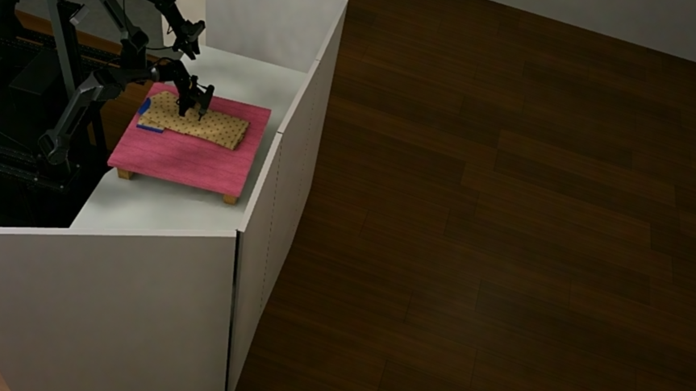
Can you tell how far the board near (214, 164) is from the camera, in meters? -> roughly 2.25 meters
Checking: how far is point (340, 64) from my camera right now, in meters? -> roughly 4.06 meters
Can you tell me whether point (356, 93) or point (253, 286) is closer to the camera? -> point (253, 286)
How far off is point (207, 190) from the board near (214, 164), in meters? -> roughly 0.11 meters
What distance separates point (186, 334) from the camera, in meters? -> roughly 2.04 meters
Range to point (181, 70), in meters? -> roughly 2.14 meters
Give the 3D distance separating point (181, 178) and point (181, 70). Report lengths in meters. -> roughly 0.37 meters
